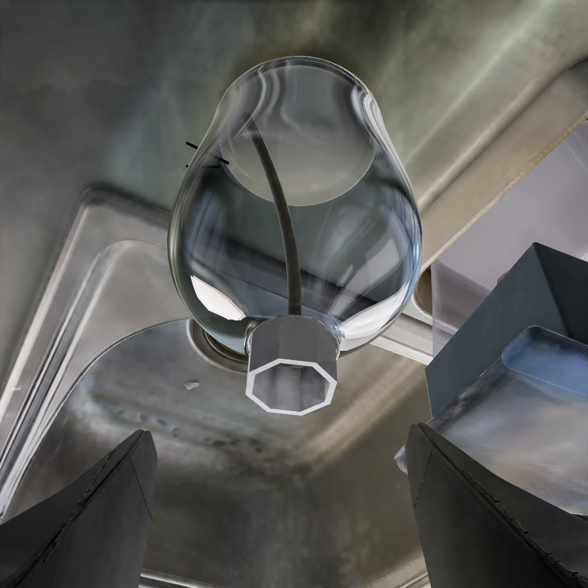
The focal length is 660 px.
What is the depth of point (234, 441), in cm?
68.7
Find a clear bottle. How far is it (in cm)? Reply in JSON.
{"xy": [266, 275], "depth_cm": 15.4}
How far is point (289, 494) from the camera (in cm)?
68.9
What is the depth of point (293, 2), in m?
0.200
